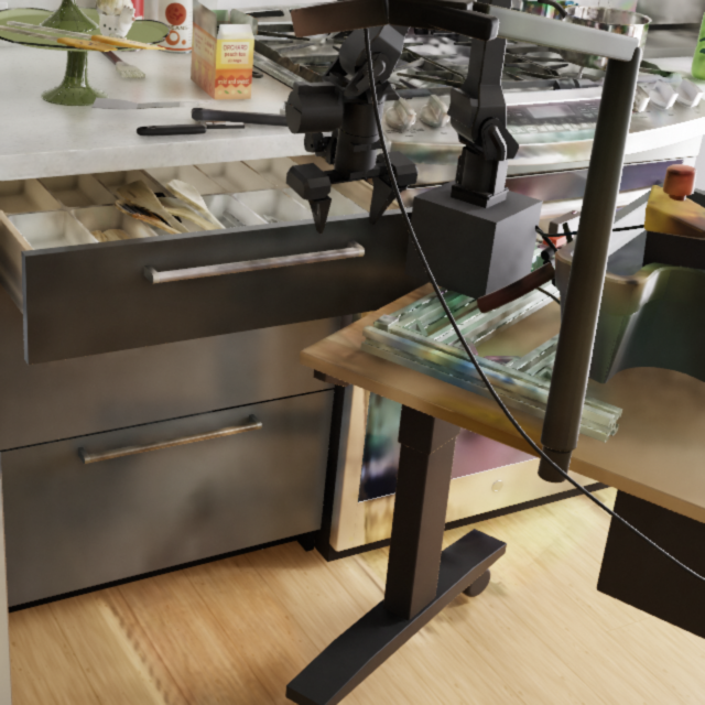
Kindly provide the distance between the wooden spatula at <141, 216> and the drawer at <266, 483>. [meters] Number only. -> 0.65
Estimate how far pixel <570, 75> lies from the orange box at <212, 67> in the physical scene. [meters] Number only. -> 0.80
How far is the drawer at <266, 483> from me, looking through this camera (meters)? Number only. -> 2.36
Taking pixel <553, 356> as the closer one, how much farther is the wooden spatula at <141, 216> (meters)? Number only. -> 0.27
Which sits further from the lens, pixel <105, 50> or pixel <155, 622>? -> pixel <155, 622>
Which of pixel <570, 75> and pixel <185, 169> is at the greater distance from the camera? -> pixel <570, 75>
